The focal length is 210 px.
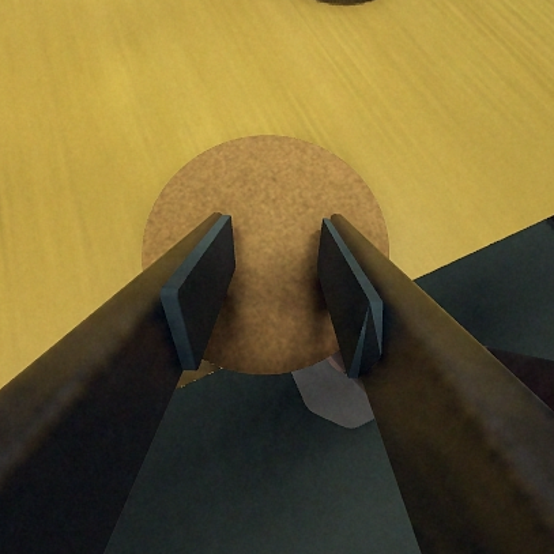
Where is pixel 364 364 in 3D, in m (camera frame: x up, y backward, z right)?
(-0.015, -0.042, 0.016)

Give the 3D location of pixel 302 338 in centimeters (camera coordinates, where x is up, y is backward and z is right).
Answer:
(-2.0, -7.9, 0.8)

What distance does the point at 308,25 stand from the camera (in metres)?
0.098

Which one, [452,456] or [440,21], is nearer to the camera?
[452,456]

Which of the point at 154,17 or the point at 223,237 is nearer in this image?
the point at 223,237

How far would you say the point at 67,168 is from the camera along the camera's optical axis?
87 millimetres

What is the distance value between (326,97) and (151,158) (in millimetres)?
92

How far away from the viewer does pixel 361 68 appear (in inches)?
3.74

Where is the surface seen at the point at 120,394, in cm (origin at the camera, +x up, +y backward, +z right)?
(-1.4, -2.7, -2.0)

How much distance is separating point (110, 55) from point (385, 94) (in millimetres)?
153

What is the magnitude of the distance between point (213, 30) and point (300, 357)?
0.578 feet

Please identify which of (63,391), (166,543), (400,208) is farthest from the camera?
(166,543)

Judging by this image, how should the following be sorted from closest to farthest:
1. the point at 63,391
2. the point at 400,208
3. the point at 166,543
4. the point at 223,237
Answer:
the point at 63,391
the point at 223,237
the point at 400,208
the point at 166,543

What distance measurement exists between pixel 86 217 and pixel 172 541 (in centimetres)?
111.3

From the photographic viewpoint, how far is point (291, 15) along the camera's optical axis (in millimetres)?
98

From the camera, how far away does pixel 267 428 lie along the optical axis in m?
0.796

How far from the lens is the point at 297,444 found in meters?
0.794

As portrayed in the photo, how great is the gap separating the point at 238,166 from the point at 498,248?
3.916ft

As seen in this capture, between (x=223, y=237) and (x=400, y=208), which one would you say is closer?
(x=223, y=237)

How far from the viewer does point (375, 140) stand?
91 mm

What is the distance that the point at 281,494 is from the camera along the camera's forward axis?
0.780m

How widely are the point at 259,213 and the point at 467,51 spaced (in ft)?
0.459

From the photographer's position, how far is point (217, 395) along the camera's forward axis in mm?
801
